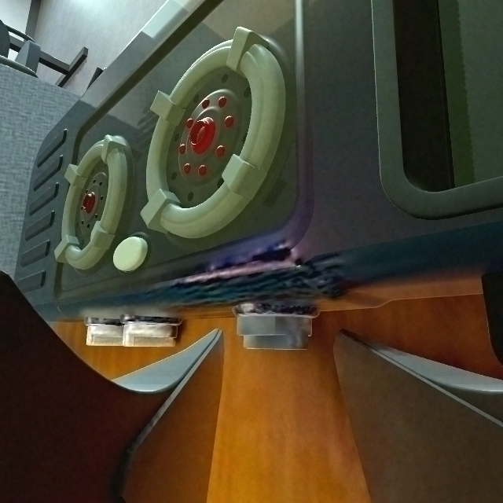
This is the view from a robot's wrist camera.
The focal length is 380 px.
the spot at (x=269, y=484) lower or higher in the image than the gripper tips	Lower
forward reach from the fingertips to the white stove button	57 millimeters
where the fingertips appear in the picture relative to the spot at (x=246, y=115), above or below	Below
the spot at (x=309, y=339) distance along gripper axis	13 millimeters
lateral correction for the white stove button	Left
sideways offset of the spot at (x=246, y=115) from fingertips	Left by 12 millimeters
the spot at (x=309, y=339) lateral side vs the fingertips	Right
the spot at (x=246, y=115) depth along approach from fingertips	59 millimeters
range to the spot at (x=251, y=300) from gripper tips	17 millimeters
